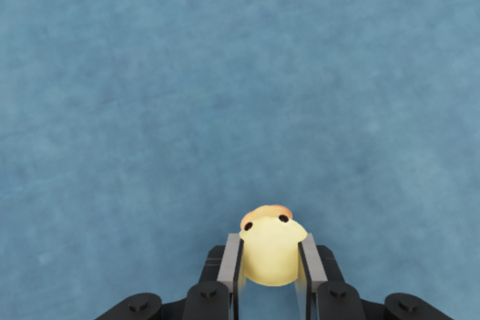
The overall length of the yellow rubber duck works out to 3.2 centimetres.
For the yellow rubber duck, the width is 2.0 centimetres.
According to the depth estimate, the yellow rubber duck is 12.7 centimetres from the camera.
